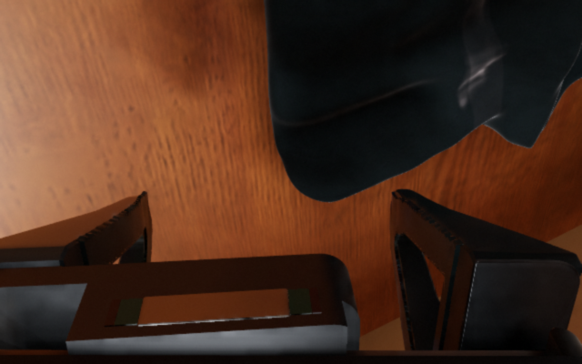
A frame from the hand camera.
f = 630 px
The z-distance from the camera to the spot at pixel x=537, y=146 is 36.2 centimeters.
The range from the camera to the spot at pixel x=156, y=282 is 10.8 centimeters.
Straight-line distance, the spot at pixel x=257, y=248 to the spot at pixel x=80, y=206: 9.2 centimeters.
